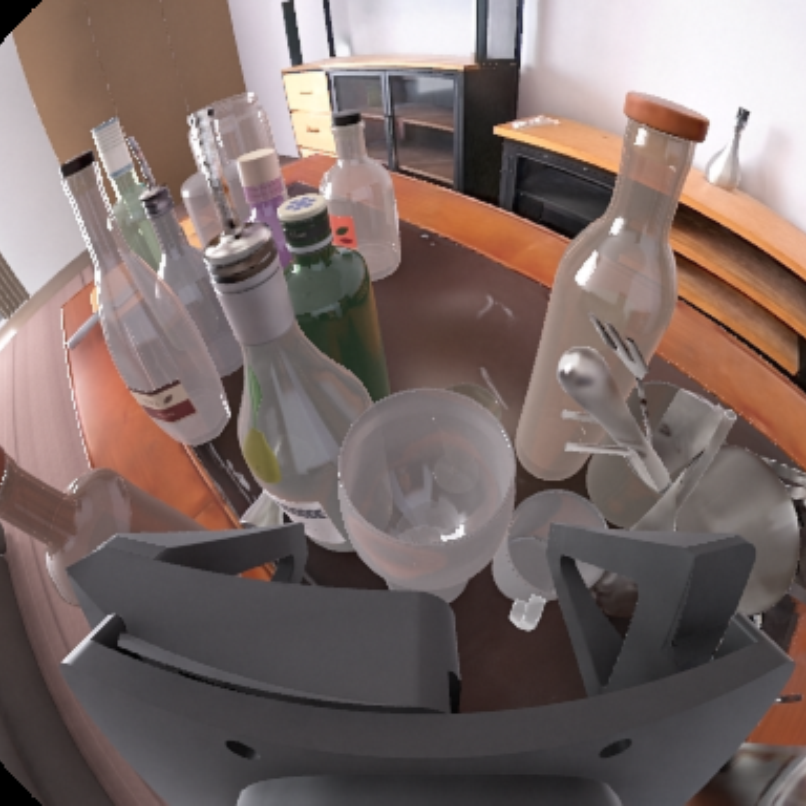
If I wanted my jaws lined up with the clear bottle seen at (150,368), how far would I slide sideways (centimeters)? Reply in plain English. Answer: That's 22.6 cm to the left.
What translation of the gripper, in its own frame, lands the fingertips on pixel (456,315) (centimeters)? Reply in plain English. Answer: The gripper should go 3.7 cm to the right, 10.4 cm up and 35.2 cm forward.
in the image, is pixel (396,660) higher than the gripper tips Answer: No.
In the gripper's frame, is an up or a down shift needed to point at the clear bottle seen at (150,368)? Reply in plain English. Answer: Shift up.
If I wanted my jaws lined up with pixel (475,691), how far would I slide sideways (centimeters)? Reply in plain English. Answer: That's 3.7 cm to the right.
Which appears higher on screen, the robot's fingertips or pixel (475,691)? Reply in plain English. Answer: The robot's fingertips are higher in the 2D image.
